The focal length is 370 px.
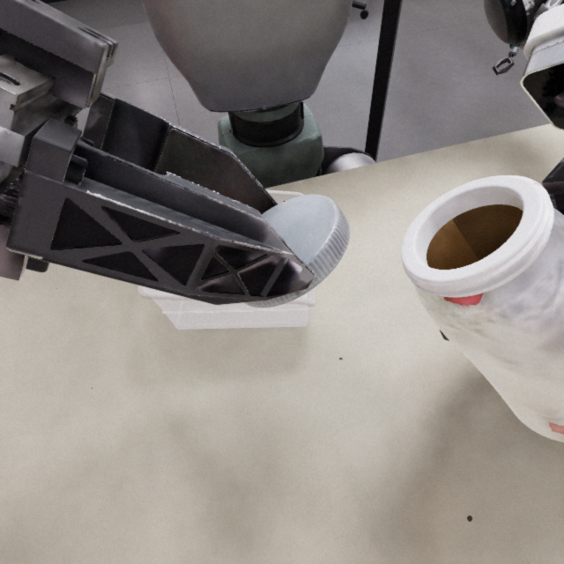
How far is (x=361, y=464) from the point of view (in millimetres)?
193

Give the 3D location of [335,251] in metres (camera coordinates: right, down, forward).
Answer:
(0.017, -0.010, 0.122)

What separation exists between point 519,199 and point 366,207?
0.209 m

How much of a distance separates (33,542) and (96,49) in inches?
8.59

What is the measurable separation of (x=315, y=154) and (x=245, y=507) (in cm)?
41.1

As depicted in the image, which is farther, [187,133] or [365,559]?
[365,559]

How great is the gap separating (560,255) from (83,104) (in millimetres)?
128

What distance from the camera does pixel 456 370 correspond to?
0.222m

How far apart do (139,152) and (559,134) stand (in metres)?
0.408

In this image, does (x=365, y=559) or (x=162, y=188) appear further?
(x=365, y=559)

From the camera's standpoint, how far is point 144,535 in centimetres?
18.0

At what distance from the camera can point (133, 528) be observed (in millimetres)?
182

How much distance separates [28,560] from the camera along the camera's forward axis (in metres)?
0.176

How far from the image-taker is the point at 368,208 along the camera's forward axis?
0.315 meters

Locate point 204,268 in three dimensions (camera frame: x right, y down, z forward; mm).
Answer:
(-19, -3, 89)

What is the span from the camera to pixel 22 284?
285 millimetres

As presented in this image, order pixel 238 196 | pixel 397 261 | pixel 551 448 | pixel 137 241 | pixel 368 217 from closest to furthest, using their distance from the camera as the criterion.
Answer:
pixel 137 241
pixel 238 196
pixel 551 448
pixel 397 261
pixel 368 217

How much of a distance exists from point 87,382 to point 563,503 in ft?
0.866

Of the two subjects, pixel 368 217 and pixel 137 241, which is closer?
pixel 137 241

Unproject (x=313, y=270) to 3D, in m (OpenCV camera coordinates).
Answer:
(0.010, -0.004, 0.119)

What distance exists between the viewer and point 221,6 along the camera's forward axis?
0.987 feet

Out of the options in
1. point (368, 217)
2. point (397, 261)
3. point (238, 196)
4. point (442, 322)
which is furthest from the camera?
point (368, 217)

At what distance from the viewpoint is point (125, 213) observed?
7.7 centimetres
